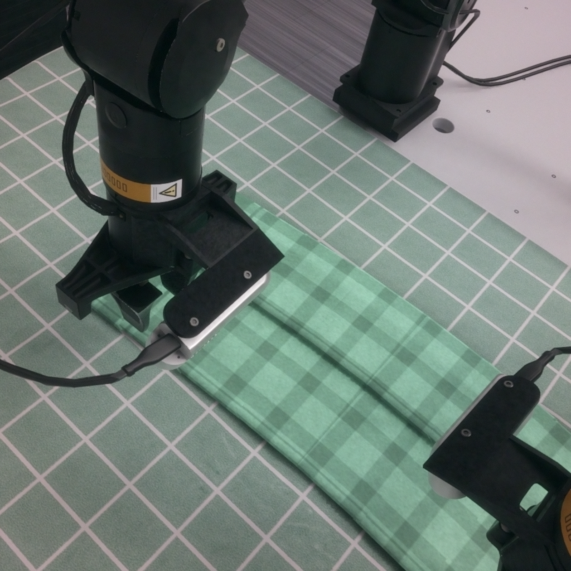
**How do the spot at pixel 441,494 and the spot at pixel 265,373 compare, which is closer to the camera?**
the spot at pixel 441,494

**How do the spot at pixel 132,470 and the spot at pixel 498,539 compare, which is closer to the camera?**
the spot at pixel 498,539

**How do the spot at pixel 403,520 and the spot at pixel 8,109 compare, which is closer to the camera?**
the spot at pixel 403,520

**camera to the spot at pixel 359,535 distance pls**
45 centimetres

